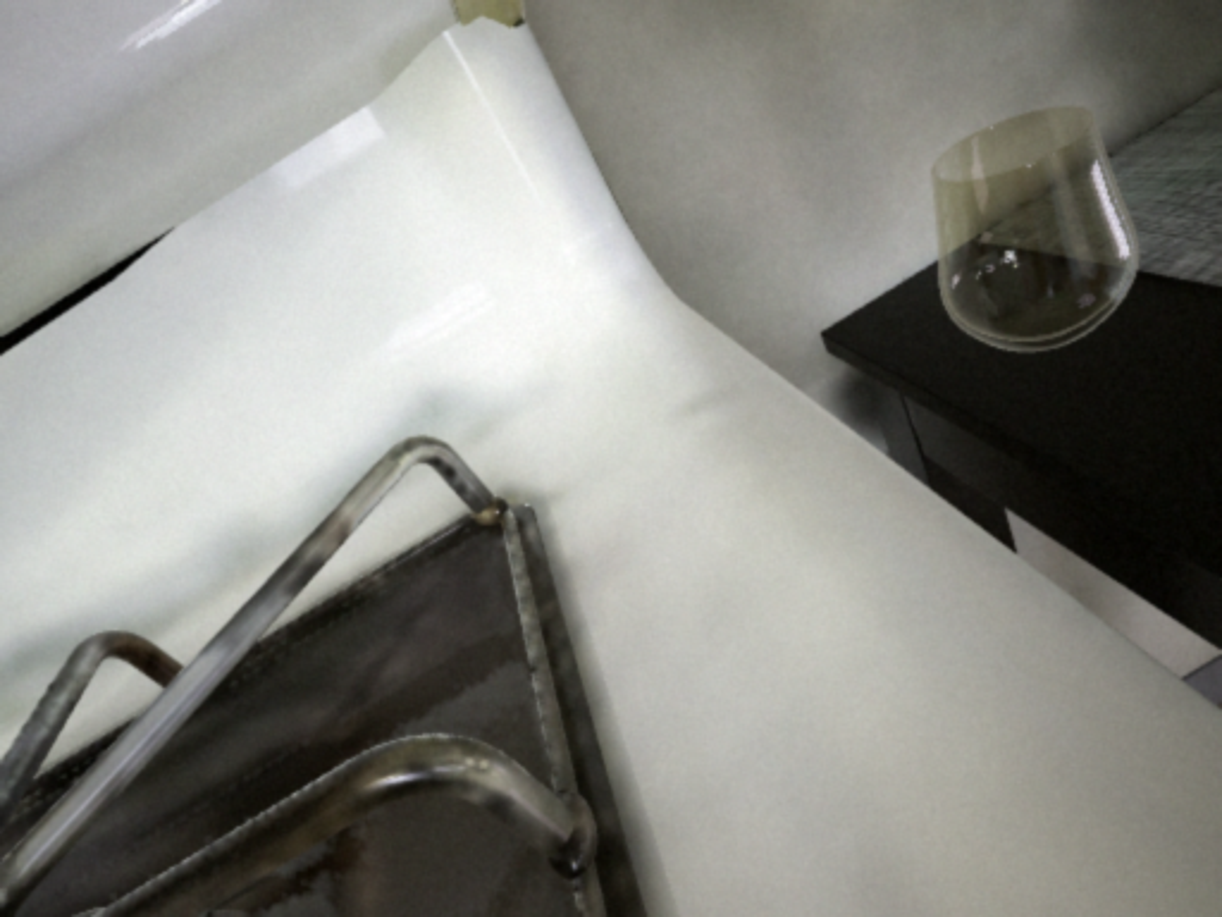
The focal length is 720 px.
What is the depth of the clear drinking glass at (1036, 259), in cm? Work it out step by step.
Real size: about 12.1 cm
Endpoints: (991, 124), (1064, 343)
Apparent size = sqrt((1064 - 991)^2 + (343 - 124)^2) = 231 px
Distance from the camera = focal length * real size / apparent size = 720 * 12.1 / 231 = 37.7 cm
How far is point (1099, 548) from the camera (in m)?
0.367
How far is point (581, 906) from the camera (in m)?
0.096
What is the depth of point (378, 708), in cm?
19.5
